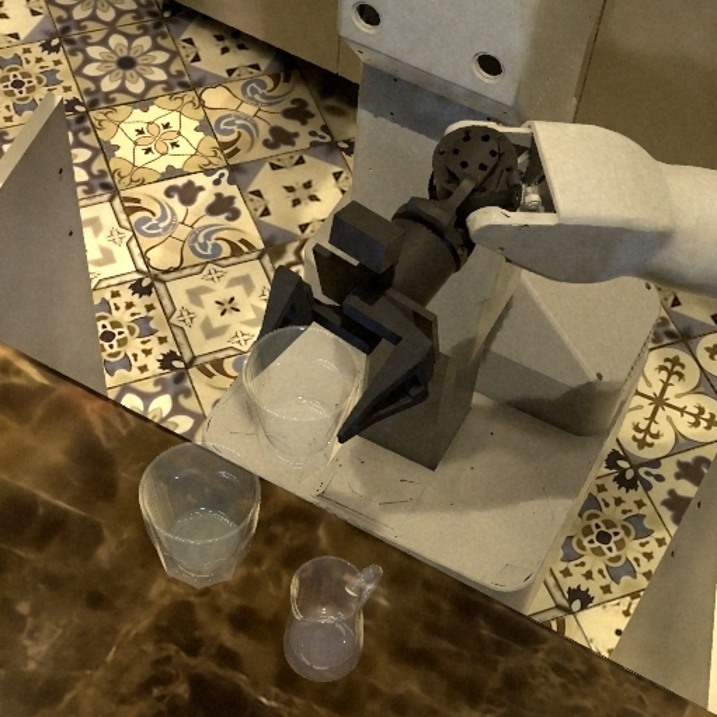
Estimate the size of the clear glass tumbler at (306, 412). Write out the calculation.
True span ≈ 10.3 cm
Opposite edges: (294, 325), (315, 469)
Span in pixels = √((315 - 294)² + (469 - 325)²) = 146 px
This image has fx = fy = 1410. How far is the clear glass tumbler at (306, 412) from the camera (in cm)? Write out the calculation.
Depth = focal length · true span / span in pixels = 1410 · 10.3 / 146 = 99.5 cm
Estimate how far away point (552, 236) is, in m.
1.039
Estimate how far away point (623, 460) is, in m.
2.271
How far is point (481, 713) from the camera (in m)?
0.955
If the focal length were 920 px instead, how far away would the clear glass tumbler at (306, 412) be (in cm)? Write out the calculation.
Depth = focal length · true span / span in pixels = 920 · 10.3 / 146 = 64.9 cm
